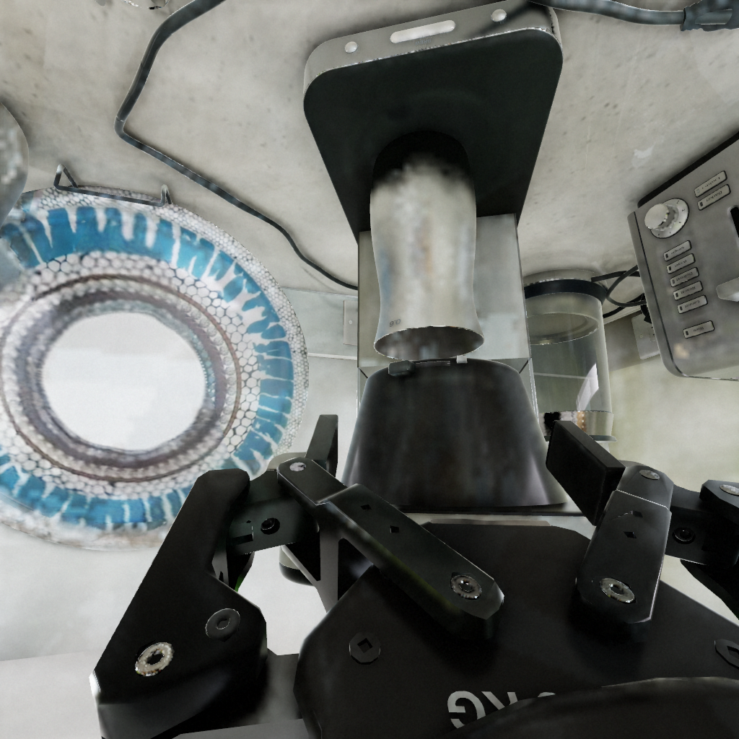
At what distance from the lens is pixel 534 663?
61mm

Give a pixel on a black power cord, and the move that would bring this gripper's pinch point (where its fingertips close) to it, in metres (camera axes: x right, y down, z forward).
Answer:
[184, 15], offset (-0.135, -0.226, 0.050)

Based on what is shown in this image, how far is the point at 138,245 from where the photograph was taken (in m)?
0.428

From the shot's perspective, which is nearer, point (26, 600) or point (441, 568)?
point (441, 568)

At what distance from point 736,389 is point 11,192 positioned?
0.891 metres

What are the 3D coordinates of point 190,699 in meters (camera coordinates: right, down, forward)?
(-0.026, 0.048, 0.056)

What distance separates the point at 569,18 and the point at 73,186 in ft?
1.496

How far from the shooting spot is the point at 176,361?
466 millimetres

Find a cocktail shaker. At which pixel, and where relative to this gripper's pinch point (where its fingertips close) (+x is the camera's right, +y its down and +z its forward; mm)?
(435, 231), offset (16, -121, 99)

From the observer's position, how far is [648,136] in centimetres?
34.3

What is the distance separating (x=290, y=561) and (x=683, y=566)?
729 mm

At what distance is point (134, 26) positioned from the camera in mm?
255

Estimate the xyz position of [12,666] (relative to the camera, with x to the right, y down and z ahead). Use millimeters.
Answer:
(-395, 329, 424)

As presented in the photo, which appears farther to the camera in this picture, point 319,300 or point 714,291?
point 319,300

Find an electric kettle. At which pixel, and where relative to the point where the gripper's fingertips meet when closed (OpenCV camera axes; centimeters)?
(530, 279), offset (21.5, -16.1, 41.2)

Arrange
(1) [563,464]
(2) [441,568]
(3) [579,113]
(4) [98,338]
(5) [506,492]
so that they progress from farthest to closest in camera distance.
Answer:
(4) [98,338] → (3) [579,113] → (5) [506,492] → (1) [563,464] → (2) [441,568]

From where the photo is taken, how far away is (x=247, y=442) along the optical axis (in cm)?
51.3

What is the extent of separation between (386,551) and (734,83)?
43.9 centimetres

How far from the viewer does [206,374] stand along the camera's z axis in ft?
1.568

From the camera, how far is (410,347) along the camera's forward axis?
325mm

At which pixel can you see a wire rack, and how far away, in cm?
(166, 195), 40.3 cm
